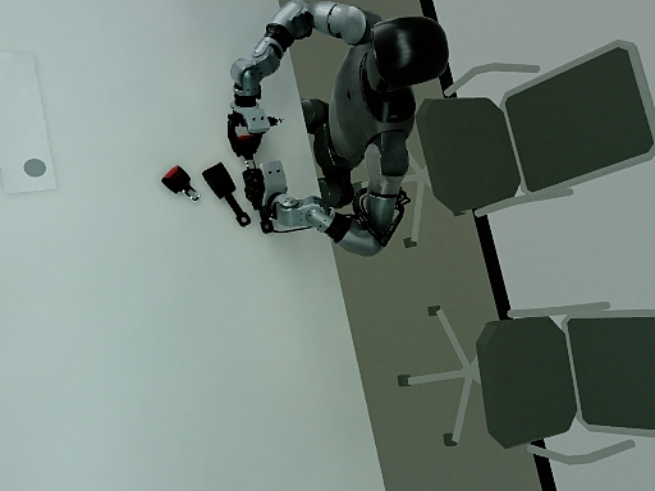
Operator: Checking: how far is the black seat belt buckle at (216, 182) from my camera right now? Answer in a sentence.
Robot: The depth of the black seat belt buckle at (216, 182) is 109.5 cm.
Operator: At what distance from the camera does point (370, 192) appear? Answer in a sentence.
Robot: In this image, the depth of point (370, 192) is roughly 100.2 cm.
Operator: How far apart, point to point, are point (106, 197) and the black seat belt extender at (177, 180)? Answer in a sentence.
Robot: From point (106, 197) to the black seat belt extender at (177, 180) it is 14.9 cm.
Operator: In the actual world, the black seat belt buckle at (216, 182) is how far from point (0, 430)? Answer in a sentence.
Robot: Measured in 3D, the distance from the black seat belt buckle at (216, 182) to point (0, 430) is 63.4 cm.
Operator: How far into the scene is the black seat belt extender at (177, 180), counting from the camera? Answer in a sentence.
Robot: From where the picture was taken, the black seat belt extender at (177, 180) is about 105.7 cm away.
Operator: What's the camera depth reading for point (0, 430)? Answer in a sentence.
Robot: Relative to the camera, point (0, 430) sits at a depth of 87.1 cm.
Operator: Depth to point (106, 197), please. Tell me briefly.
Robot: Point (106, 197) has a depth from the camera of 101.8 cm.
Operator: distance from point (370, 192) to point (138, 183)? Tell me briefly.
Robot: Going straight from point (370, 192) to point (138, 183) covers 51.0 cm.
